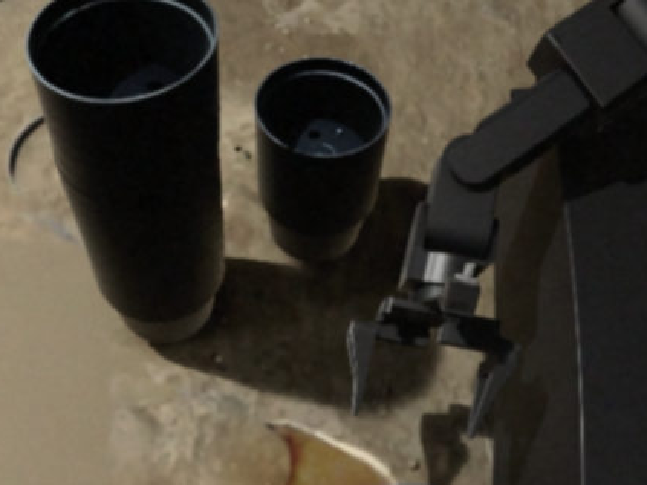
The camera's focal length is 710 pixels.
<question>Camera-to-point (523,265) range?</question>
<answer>30.8 in.</answer>
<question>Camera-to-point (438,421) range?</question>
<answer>31.9 in.</answer>
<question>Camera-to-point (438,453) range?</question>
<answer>31.2 in.</answer>
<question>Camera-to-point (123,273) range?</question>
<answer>25.0 in.</answer>
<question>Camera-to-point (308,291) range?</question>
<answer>34.2 in.</answer>
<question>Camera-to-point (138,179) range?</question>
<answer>20.2 in.</answer>
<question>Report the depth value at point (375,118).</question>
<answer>30.3 in.</answer>
